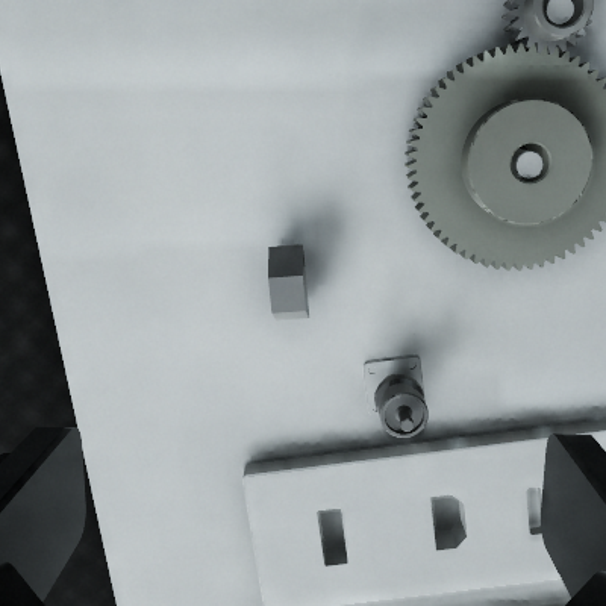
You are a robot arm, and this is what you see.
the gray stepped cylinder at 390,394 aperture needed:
13 mm
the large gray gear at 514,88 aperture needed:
61 mm
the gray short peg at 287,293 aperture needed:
10 mm
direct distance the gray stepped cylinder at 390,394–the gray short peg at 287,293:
41 mm
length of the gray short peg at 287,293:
21 mm
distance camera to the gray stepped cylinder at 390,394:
217 mm
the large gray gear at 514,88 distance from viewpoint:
212 mm
